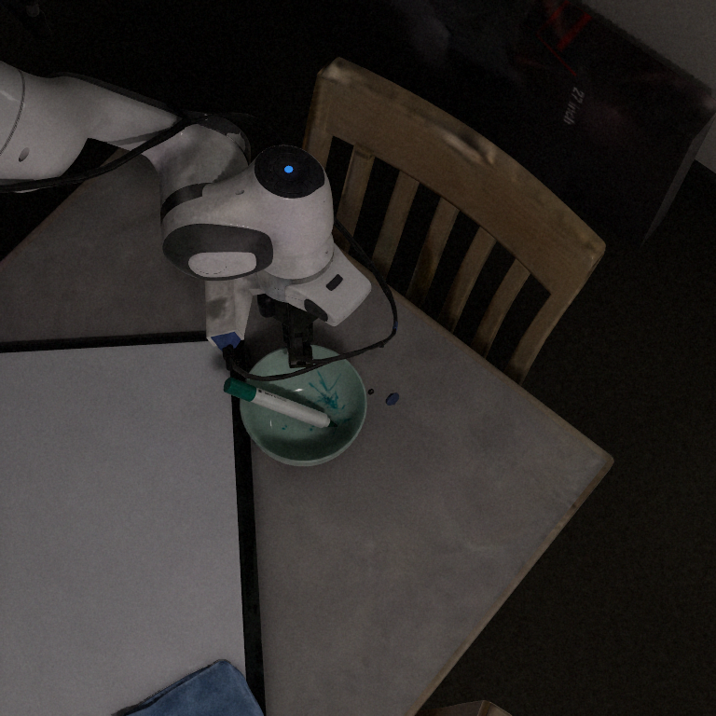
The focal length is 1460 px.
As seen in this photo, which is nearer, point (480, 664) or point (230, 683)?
point (230, 683)

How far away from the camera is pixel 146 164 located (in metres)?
1.915

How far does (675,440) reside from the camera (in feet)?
8.561

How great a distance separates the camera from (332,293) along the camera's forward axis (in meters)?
1.559

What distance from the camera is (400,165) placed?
1871 mm

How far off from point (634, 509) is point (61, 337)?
1.167m

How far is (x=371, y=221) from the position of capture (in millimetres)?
2750

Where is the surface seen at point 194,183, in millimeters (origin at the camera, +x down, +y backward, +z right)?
(-179, -1490, -167)

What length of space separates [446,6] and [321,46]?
408 mm

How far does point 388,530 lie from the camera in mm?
1742

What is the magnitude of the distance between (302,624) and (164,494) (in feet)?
0.735

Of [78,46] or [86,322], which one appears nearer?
[86,322]

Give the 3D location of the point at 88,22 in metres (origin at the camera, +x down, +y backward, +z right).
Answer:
(-0.664, -2.890, -0.534)

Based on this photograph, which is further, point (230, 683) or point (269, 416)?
point (269, 416)

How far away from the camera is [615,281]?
2.724 meters

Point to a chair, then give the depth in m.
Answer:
(551, 250), 1.780 m

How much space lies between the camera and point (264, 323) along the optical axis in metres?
1.837

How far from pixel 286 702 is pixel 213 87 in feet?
4.968

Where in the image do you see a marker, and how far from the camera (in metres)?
(304, 412), 1.731 metres
